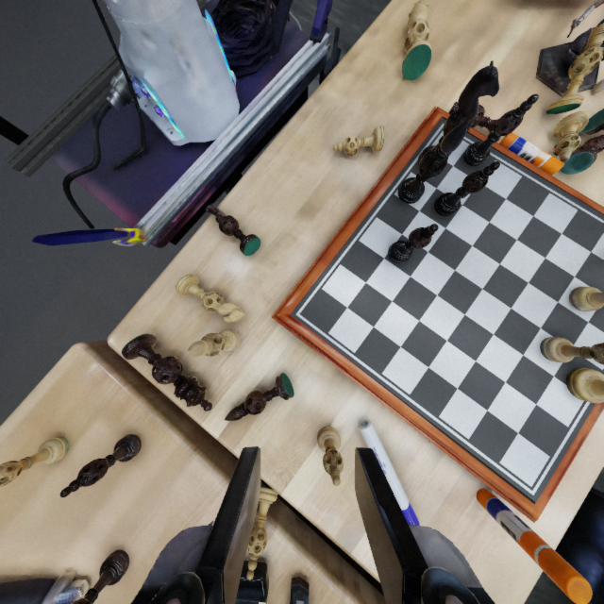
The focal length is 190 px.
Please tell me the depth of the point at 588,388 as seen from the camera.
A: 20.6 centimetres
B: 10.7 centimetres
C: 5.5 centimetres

A

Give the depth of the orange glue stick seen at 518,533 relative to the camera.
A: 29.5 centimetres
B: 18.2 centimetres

B

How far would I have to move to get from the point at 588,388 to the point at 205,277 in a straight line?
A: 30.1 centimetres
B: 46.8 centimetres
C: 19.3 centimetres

B

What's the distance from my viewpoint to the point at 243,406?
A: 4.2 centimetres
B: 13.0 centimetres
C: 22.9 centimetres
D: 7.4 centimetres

C

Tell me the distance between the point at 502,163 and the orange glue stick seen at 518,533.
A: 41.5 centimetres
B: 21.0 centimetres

A

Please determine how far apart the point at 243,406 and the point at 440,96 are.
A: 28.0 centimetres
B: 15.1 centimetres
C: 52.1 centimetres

C

